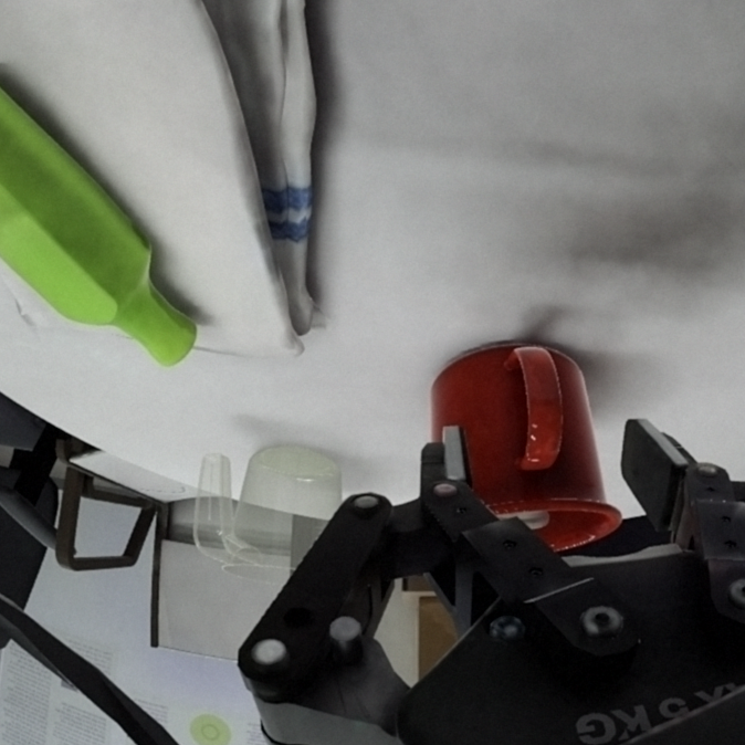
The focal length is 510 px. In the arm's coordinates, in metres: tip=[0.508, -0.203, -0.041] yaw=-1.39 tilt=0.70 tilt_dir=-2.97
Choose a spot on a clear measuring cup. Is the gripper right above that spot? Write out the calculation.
Clear measuring cup: at (255, 547)
Spot straight below the gripper: (536, 409)
Error right in the picture ≈ -0.139 m
Error up in the picture ≈ -0.139 m
Picture right, in the arm's axes = (cos(yaw), sin(yaw)) = (cos(-1.39), sin(-1.39)) = (0.180, -0.984)
Picture up, in the arm's axes = (-sin(yaw), cos(yaw)) = (0.984, 0.180)
Move = error right × picture right + error up × picture up = -0.139 × (0.180, -0.984) + (-0.139) × (0.984, 0.180) = (-0.162, 0.112) m
Goal = tip + move = (0.508, -0.203) + (-0.162, 0.112) = (0.346, -0.091) m
Length of the move = √((-0.162)² + 0.112²) = 0.197 m
Lined up (within 0.02 m)? 0.197 ≥ 0.02, so no
